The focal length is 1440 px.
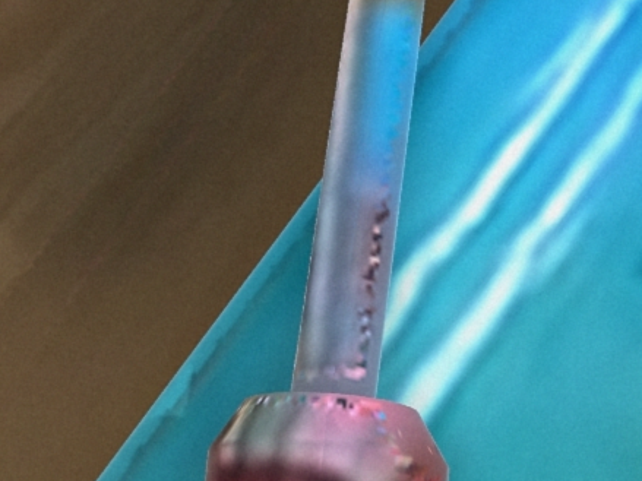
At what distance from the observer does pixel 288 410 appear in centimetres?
10.6

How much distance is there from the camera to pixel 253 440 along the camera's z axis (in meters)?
0.10

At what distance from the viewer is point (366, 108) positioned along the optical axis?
118 mm

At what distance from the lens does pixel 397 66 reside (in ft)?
0.39

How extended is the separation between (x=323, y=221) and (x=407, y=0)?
2.1 cm

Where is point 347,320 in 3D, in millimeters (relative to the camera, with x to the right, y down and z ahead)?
(2, 6, 112)

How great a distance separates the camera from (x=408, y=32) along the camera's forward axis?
121 millimetres

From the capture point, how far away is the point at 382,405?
0.11 metres

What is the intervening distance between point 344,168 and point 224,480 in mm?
27

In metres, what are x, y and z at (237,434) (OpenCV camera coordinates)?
(-0.006, 0.015, 0.107)

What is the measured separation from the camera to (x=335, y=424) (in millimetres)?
105

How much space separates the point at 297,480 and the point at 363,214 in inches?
0.93

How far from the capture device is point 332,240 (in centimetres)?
11.5

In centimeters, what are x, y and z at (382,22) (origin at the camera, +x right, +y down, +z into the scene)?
(0.5, -1.8, 12.1)

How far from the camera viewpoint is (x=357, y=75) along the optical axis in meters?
0.12
